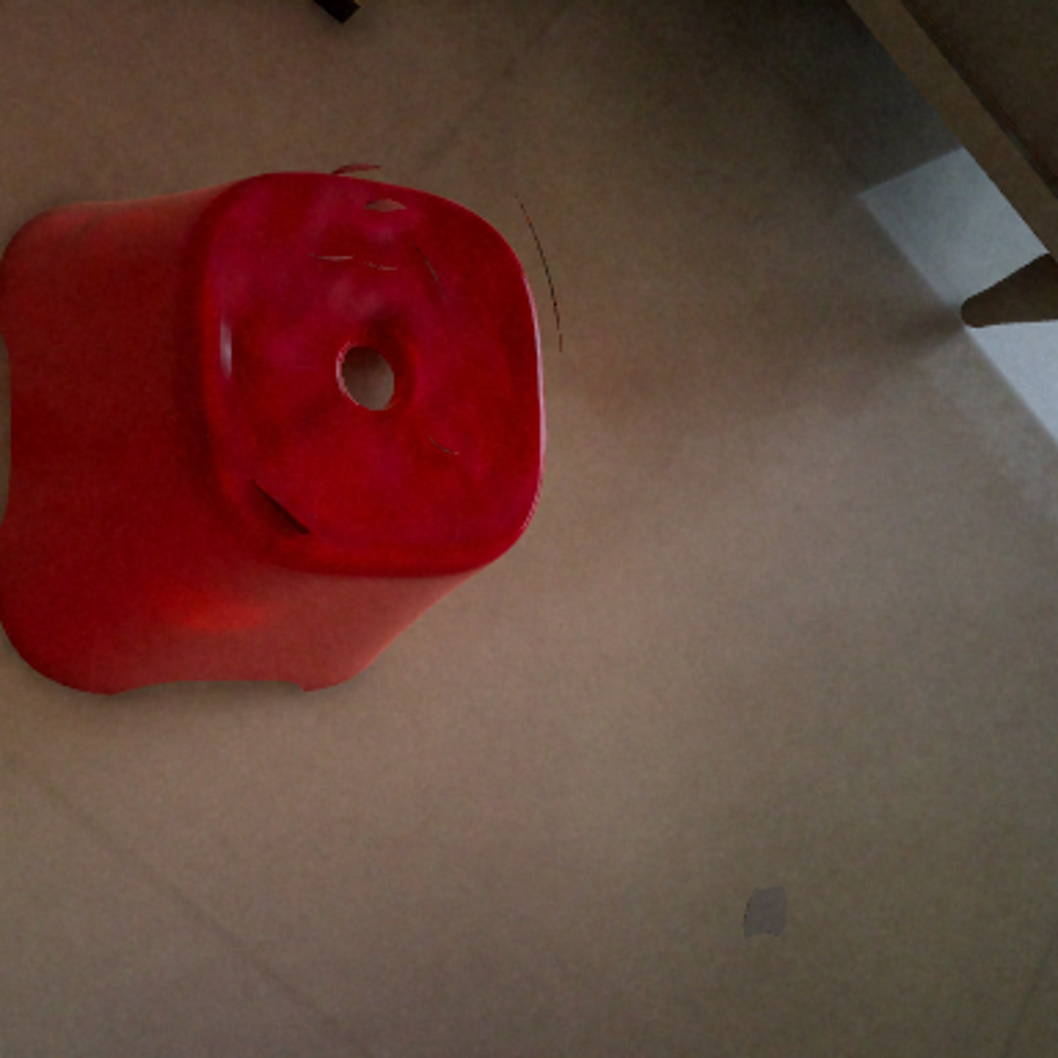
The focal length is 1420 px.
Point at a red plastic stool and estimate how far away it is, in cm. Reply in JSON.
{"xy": [227, 343], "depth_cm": 64.1}
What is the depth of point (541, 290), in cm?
100.2
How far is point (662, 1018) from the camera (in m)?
0.964
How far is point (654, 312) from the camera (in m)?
1.048
